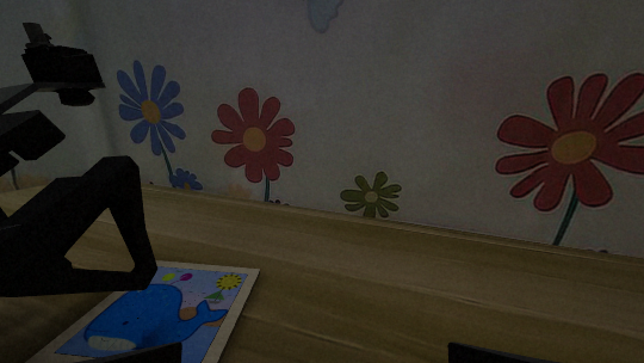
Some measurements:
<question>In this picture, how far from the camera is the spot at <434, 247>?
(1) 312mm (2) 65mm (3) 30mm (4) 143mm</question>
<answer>1</answer>
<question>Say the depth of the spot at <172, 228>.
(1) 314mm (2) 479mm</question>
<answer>1</answer>
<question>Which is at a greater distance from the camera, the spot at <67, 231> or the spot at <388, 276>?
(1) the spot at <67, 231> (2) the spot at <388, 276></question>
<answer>2</answer>
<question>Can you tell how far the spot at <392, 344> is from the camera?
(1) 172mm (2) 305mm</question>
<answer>1</answer>
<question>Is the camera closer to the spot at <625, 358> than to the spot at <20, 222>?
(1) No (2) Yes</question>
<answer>1</answer>
